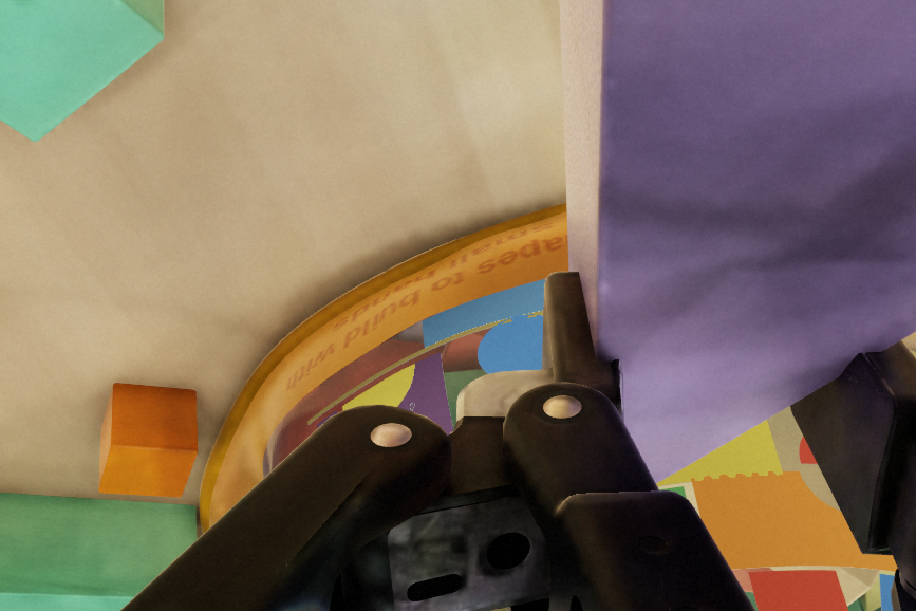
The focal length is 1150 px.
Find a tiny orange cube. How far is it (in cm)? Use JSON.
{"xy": [153, 429], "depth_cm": 33.6}
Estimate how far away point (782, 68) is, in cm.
8.7
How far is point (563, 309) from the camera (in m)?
0.150
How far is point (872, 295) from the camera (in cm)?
12.5
